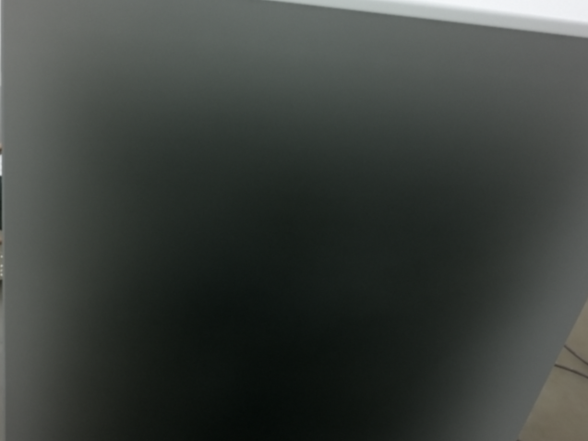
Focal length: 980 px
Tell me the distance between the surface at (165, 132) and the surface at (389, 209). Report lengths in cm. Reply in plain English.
22.0 centimeters or so.

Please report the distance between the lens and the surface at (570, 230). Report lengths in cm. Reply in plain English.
The camera is 93.5 centimeters from the surface at (570, 230).

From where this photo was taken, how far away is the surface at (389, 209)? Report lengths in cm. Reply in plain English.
Roughly 90.2 centimeters.

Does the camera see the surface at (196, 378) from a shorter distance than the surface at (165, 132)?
nope

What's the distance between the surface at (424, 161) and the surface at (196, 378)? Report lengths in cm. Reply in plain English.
About 34.6 centimeters, straight-line.

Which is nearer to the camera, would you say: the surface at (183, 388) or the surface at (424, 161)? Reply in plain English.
Pretty sure it's the surface at (424, 161).

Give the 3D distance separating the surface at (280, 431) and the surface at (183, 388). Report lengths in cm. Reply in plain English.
About 12.9 centimeters.

